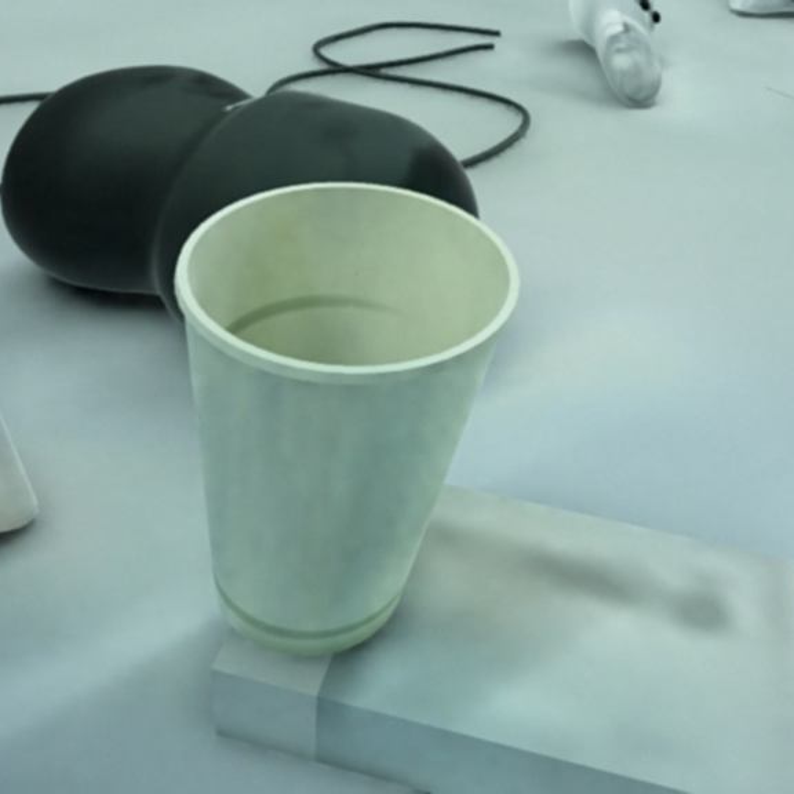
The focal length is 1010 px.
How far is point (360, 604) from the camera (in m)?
0.21
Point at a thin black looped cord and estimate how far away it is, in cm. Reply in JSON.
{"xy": [314, 50], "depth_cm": 60.8}
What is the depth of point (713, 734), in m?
0.21
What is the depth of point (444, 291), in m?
0.22
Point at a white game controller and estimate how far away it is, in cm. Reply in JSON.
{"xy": [607, 31], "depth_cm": 59.6}
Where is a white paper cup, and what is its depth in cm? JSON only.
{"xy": [357, 378], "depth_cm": 16.5}
